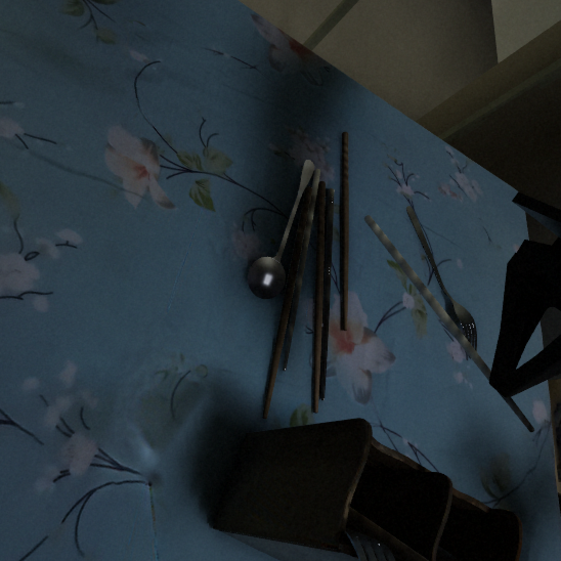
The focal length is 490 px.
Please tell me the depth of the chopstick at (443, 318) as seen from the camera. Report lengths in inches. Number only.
13.6
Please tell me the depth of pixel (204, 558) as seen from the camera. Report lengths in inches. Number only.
13.6
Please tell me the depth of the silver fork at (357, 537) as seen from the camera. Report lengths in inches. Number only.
10.1
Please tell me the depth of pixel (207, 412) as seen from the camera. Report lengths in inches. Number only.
15.0
